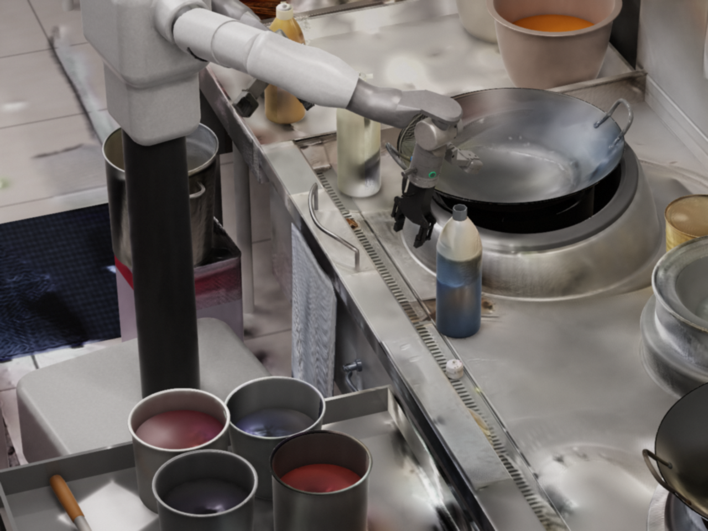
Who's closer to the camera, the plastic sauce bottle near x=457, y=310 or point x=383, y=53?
The plastic sauce bottle near x=457, y=310.
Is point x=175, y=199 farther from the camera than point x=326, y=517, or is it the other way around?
Point x=175, y=199.
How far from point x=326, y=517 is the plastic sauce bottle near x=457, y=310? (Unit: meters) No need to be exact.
0.7 m.
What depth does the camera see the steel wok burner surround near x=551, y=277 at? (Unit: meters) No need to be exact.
4.7 m.
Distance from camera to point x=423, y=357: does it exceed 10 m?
Nope.
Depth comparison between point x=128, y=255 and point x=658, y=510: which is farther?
Point x=128, y=255.
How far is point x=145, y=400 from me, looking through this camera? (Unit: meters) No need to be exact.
4.2 m.
